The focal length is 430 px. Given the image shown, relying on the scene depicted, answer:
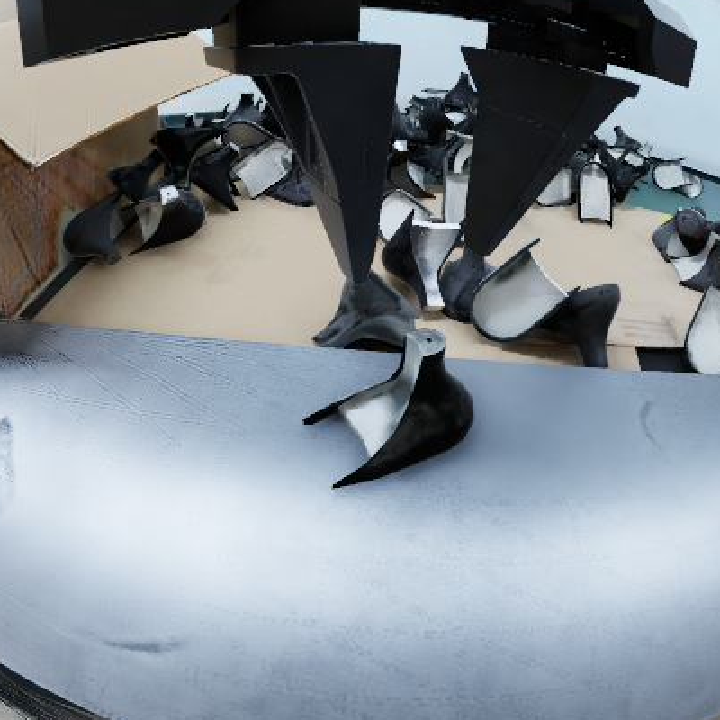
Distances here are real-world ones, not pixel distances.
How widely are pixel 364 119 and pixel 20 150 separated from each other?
0.202 metres

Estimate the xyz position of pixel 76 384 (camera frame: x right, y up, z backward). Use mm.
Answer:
(-152, -16, -198)

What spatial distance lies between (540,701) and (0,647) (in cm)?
19.7

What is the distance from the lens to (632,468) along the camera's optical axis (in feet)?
0.569

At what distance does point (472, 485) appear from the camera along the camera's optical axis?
17.1cm

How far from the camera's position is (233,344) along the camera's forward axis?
0.225 metres

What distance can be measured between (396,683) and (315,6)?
0.179m

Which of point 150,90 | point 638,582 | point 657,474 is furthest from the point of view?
point 150,90

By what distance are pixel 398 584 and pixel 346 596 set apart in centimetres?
1.9

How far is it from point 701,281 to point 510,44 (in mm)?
326

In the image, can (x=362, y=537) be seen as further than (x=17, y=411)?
No

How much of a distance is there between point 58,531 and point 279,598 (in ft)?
0.320

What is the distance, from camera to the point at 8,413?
0.179m

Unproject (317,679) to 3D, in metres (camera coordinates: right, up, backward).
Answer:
(-0.013, -0.105, -0.115)

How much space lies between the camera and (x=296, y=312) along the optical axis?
268mm

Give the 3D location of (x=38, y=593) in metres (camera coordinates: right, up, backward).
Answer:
(-0.125, -0.095, -0.120)

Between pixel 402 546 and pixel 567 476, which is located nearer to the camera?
pixel 402 546

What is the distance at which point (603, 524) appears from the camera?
0.155 meters

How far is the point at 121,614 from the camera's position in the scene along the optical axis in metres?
0.122

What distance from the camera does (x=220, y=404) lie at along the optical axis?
196 millimetres

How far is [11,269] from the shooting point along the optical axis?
248mm

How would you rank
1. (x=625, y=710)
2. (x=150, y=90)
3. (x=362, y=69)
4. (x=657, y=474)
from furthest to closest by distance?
(x=150, y=90), (x=657, y=474), (x=625, y=710), (x=362, y=69)

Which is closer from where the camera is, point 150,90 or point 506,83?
point 506,83
